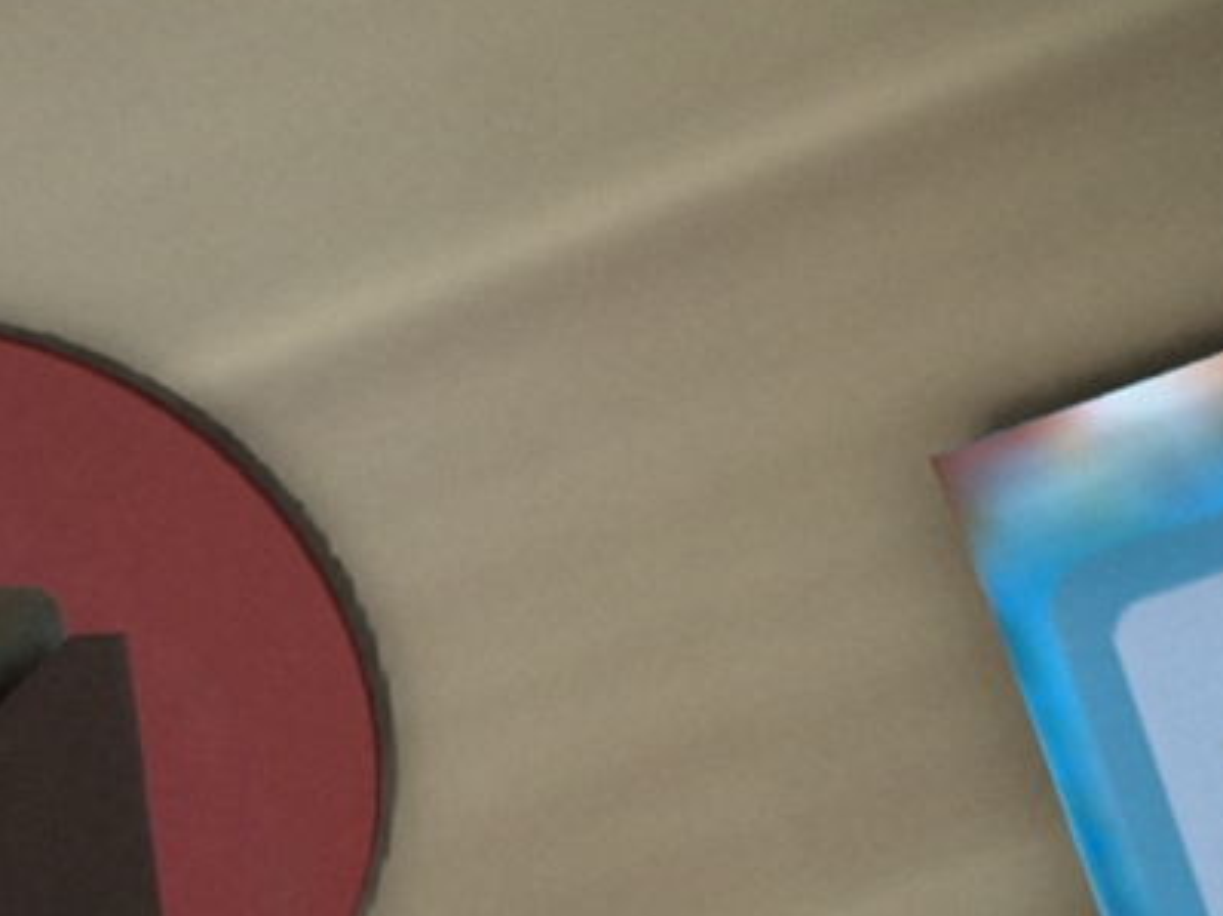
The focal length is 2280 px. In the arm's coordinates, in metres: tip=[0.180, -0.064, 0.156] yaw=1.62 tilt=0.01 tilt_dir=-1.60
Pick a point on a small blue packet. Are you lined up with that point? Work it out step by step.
Small blue packet: pixel (1200, 647)
Going straight down, the gripper lands at: (866, 280)
Gap right in the image: about 0.030 m
Gap up in the image: about -0.032 m
Image right, in the arm's axes = (cos(yaw), sin(yaw)) = (cos(1.62), sin(1.62)) = (-0.049, 0.999)
Image up, in the arm's axes = (-sin(yaw), cos(yaw)) = (-0.999, -0.049)
Move = gap right * image right + gap up * image up = 0.030 * (-0.049, 0.999) + (-0.032) * (-0.999, -0.049) = (0.030, 0.032) m
Goal = tip + move = (0.180, -0.064) + (0.030, 0.032) = (0.210, -0.032) m
Length of the move = sqrt(0.030^2 + 0.032^2) = 0.044 m
Lined up (within 0.02 m)? 0.044 >= 0.02, so no
